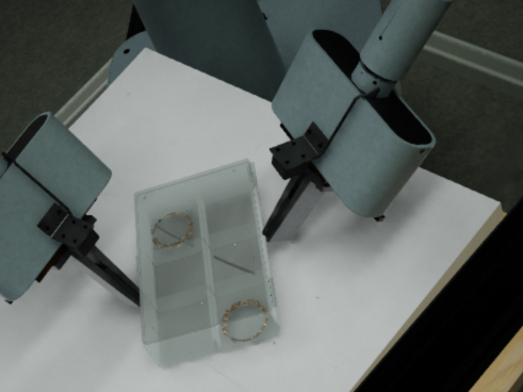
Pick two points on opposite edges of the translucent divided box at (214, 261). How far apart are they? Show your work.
Real size ≈ 12.6 cm
Edge pixels: (138, 274), (268, 253)
Size in the image = sqrt((268 - 138)^2 + (274 - 253)^2) = 132 px
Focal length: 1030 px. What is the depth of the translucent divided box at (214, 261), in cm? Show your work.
Distance from the camera = focal length * real size / size in the image = 1030 * 12.6 / 132 = 98.3 cm
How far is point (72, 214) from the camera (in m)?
0.943
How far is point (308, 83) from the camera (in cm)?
89.7
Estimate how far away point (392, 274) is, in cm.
93.6
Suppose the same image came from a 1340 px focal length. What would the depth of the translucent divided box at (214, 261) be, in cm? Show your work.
Distance from the camera = focal length * real size / size in the image = 1340 * 12.6 / 132 = 127.9 cm
